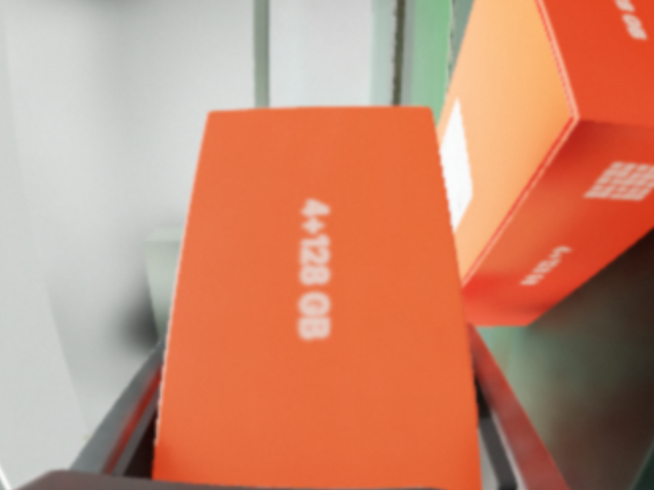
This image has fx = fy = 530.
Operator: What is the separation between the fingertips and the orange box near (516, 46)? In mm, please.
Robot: 107 mm
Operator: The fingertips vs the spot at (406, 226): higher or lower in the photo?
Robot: lower
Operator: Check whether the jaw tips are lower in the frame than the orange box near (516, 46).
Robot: yes
